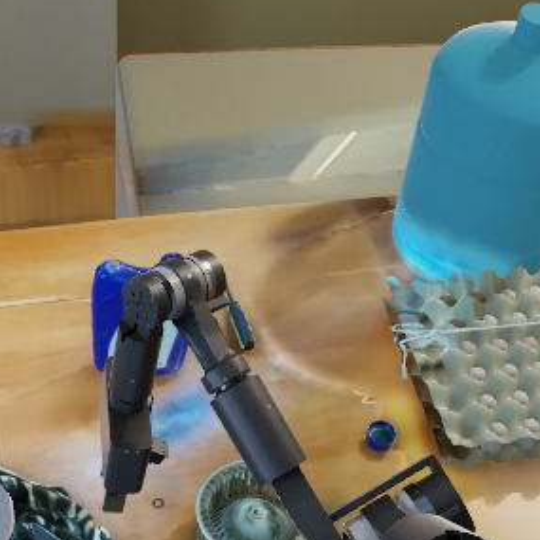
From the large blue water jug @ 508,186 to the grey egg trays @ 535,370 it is 26 centimeters.
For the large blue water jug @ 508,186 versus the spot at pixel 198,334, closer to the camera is the spot at pixel 198,334.
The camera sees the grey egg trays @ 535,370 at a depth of 165 centimeters.
